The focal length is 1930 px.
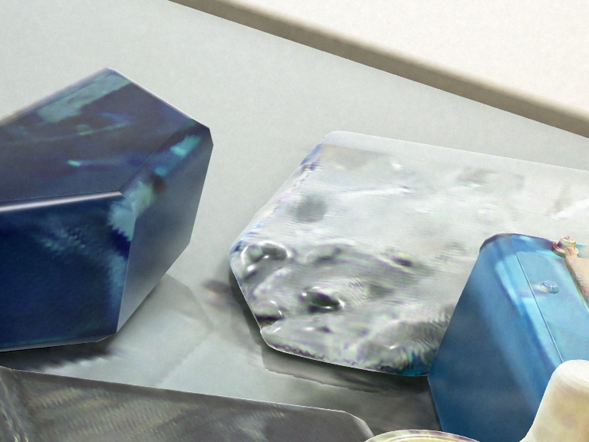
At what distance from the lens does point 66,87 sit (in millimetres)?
792

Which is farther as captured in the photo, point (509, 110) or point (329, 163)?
point (509, 110)

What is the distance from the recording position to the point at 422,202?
89.9 centimetres

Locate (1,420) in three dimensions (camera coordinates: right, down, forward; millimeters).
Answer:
(-90, 61, 595)

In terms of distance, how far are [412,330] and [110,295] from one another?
13.2 cm

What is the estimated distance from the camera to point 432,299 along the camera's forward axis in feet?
2.667

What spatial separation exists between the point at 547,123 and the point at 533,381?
476 millimetres

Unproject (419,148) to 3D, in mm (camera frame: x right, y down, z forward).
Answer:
(63, -37, 985)

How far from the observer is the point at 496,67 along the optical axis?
114.1 centimetres

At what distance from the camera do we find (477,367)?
71.9 centimetres

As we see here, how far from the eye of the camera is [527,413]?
65.5 centimetres

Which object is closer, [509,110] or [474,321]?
[474,321]

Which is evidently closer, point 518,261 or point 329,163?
point 518,261

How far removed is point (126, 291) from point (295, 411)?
92 mm

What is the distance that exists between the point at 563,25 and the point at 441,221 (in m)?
0.404

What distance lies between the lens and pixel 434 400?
2.509 feet

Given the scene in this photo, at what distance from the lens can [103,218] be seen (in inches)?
28.12
